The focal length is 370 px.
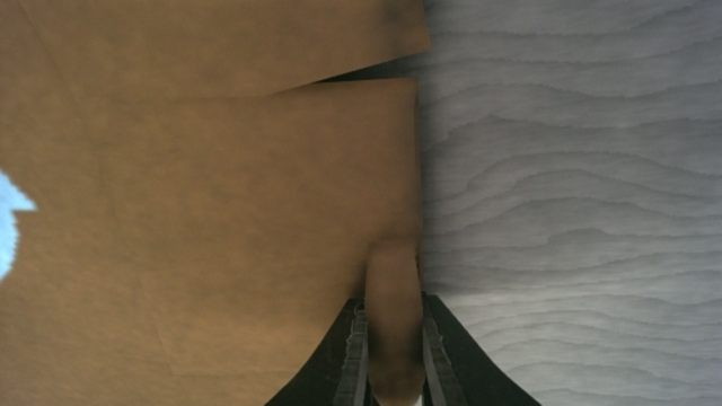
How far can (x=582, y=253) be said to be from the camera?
9.1 centimetres

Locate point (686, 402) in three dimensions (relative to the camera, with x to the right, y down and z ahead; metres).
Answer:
(0.090, 0.055, 0.104)

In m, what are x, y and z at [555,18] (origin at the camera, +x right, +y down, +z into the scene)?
(0.038, -0.036, 0.073)

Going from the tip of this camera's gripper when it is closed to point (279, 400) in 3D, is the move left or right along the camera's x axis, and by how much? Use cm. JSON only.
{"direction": "left", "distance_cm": 2.0}

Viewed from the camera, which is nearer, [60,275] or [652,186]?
[652,186]

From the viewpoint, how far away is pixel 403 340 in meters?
0.07

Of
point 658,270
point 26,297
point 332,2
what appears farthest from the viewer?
point 26,297

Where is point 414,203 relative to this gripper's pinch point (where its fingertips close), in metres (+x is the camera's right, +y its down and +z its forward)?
(0.003, -0.028, -0.013)

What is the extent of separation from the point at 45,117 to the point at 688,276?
0.15 m

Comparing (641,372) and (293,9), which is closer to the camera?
(293,9)

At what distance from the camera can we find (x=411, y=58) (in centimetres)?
8.0

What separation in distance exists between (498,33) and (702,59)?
3.9cm

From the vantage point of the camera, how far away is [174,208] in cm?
8.7

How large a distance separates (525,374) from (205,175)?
102 mm

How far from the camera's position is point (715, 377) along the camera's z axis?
0.10m

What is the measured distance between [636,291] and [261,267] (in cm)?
9.3

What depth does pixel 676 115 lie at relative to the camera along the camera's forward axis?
0.08 metres

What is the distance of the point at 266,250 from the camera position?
0.09m

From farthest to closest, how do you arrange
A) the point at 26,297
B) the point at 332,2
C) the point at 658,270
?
the point at 26,297, the point at 658,270, the point at 332,2

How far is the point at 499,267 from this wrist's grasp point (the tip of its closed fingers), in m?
0.03

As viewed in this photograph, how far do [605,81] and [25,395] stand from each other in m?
0.20

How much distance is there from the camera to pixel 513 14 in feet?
0.24

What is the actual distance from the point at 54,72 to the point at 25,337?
0.09 metres

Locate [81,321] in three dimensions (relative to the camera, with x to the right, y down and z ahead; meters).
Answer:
(-0.082, 0.035, 0.110)

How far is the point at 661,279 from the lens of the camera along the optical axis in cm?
9.1

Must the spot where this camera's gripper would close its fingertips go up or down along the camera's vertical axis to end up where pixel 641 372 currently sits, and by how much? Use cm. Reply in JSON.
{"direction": "down", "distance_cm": 1.8}

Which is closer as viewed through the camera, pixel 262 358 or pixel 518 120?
pixel 518 120
